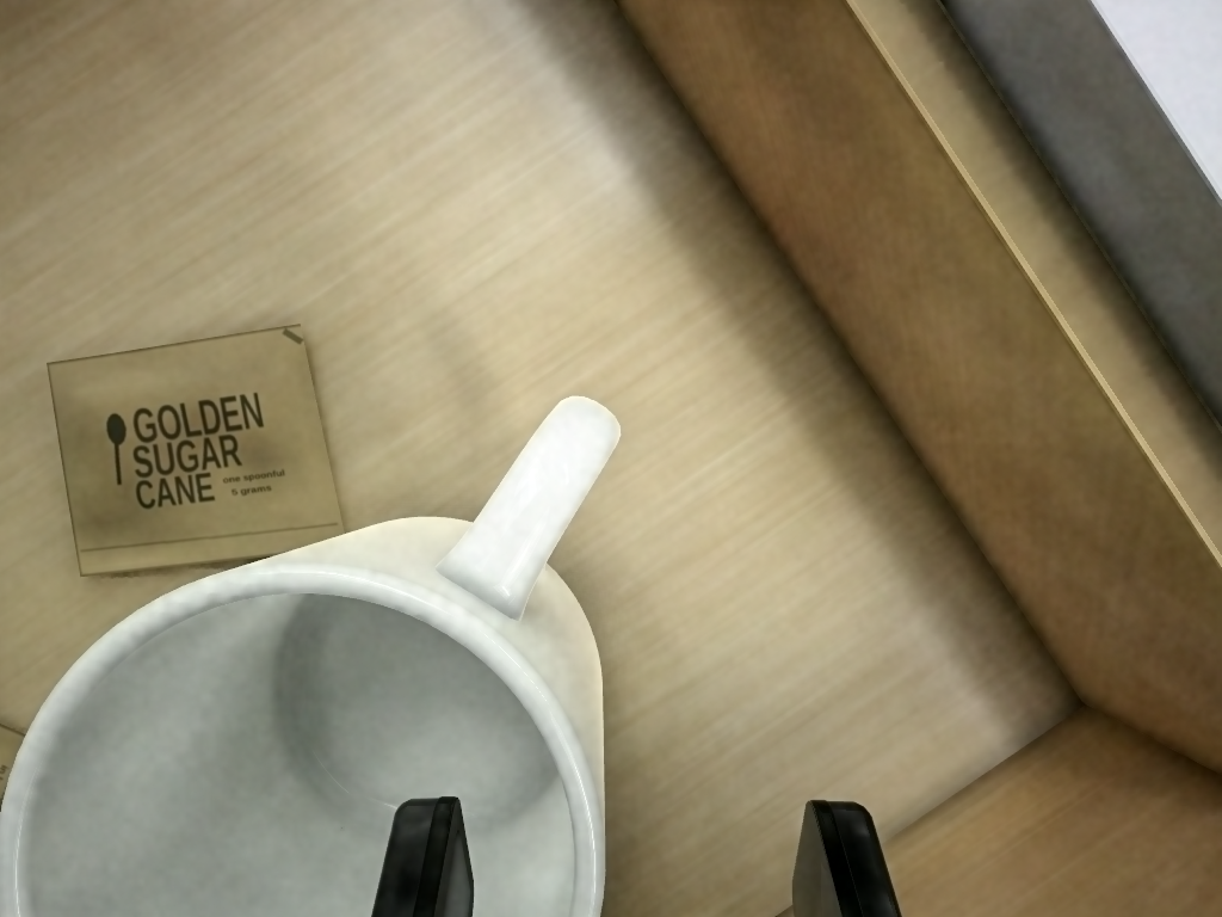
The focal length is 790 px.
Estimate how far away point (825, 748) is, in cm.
19.4
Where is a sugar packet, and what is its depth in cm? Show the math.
Pixel: (161, 481)
Edges: (63, 474), (323, 434)
Size in the image = √((323 − 63)² + (474 − 434)²) = 263 px
Actual size ≈ 6.3 cm
Depth = focal length × actual size / size in the image = 790 × 6.3 / 263 = 18.9 cm
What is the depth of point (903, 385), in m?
0.175
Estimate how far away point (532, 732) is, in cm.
18.5
